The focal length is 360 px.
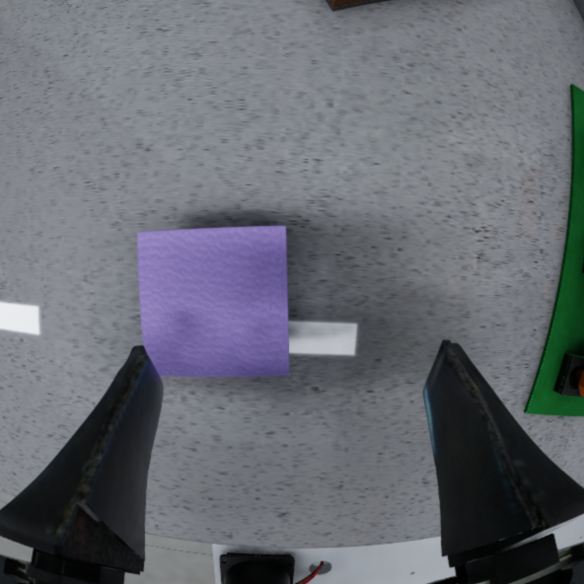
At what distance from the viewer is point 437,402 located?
0.351 feet

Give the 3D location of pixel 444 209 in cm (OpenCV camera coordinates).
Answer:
(9.0, -4.8, 19.7)

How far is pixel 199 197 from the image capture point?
190 mm

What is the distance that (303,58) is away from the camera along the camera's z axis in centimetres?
18.5

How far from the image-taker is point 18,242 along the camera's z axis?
0.186m

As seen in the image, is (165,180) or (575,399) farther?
(575,399)

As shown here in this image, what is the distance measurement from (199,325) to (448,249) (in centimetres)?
14.7

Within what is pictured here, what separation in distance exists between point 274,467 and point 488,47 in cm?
31.6

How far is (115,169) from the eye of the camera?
18.6 cm

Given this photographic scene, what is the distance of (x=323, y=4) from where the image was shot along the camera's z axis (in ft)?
0.594

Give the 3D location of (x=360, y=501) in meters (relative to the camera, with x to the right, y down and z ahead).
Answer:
(0.047, 0.140, 0.213)

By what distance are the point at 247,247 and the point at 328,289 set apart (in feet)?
0.245

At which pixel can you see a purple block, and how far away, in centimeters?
[218, 303], 13.7 centimeters

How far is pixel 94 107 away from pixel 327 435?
0.247 m

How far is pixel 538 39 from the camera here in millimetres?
188

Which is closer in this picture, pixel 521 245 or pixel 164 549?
pixel 521 245

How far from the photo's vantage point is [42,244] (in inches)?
7.38

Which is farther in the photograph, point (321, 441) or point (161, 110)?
point (321, 441)
